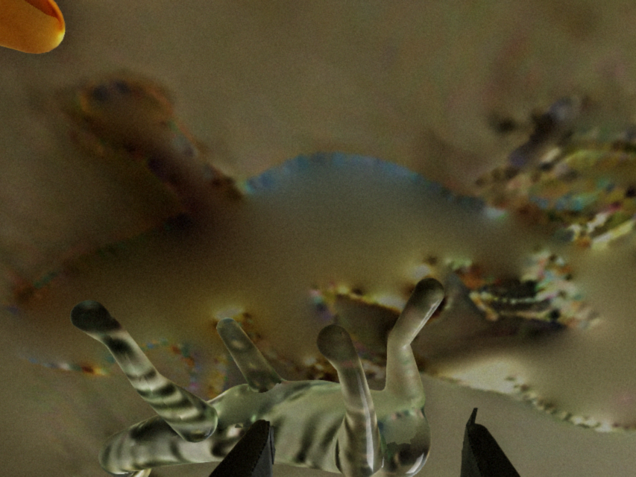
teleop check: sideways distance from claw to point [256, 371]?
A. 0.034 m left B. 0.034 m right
A

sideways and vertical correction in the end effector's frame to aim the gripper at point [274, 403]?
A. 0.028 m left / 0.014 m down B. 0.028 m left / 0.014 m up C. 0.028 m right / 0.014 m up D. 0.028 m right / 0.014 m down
A

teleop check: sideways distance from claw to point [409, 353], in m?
0.010 m right

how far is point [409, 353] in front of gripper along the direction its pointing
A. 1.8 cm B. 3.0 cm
B

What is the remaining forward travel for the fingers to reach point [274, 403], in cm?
2.2 cm

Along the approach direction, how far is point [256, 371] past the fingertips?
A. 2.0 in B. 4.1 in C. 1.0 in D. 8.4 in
C

